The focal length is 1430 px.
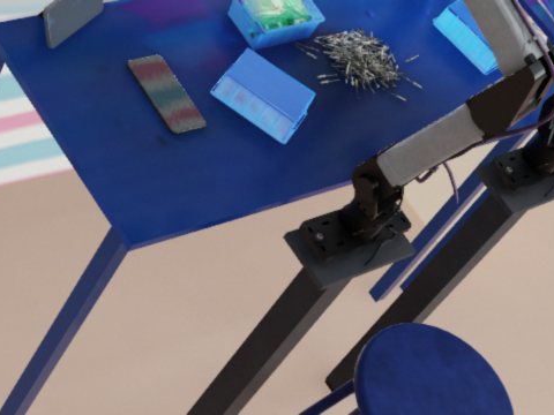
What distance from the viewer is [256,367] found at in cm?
243.3

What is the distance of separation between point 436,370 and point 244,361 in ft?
1.16

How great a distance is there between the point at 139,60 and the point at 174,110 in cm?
10.4

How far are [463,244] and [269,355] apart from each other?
0.47 meters

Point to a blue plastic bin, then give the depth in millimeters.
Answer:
(281, 96), 2300 millimeters

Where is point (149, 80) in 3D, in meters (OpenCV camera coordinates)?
(-0.199, -0.200, 2.246)

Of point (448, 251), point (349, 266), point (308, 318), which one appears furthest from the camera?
point (448, 251)

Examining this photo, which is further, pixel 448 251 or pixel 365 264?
pixel 448 251

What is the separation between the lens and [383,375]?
248.6cm

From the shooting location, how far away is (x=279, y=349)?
2.39 m

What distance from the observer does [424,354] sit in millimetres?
2558

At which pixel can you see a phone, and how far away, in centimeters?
[162, 76], 226.3 centimeters

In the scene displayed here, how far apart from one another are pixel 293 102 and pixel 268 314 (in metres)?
0.36

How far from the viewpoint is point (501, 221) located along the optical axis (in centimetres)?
256.7

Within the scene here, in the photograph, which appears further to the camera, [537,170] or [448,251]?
[448,251]

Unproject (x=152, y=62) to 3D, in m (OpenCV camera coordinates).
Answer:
(-0.196, -0.229, 2.273)

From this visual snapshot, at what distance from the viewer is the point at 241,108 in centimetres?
230.2

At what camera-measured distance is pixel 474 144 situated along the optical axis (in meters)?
2.00

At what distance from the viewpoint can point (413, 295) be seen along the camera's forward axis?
277.6 centimetres
